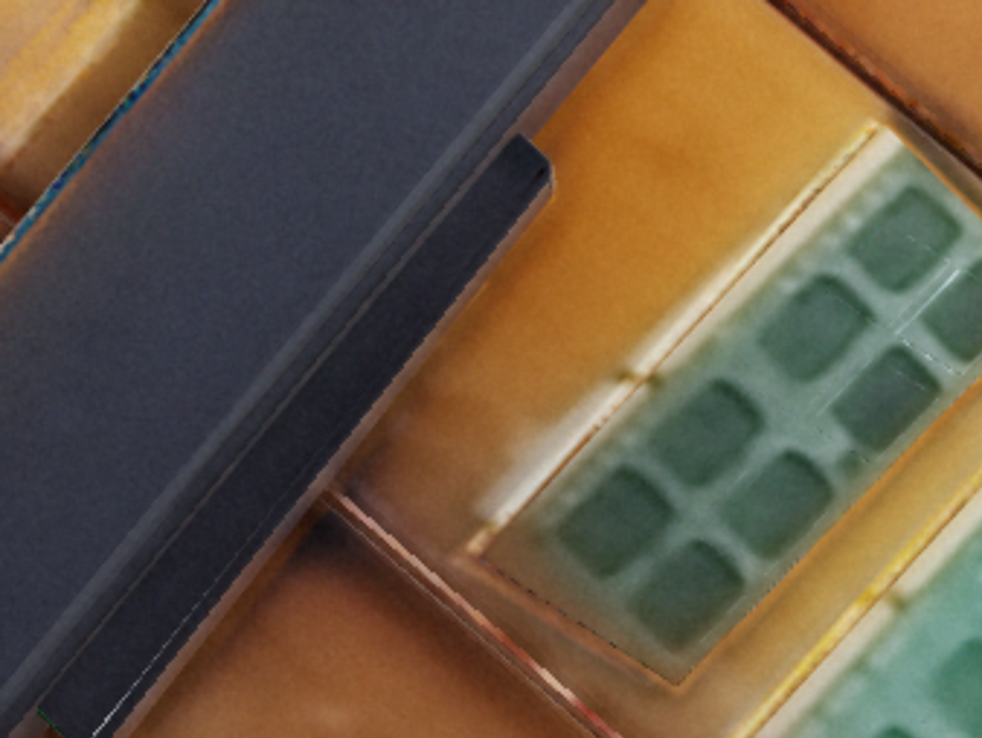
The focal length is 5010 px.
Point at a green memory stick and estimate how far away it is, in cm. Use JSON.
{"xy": [846, 312], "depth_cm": 59.3}
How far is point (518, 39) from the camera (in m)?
0.58
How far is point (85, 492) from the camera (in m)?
0.57
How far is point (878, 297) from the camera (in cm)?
59.3
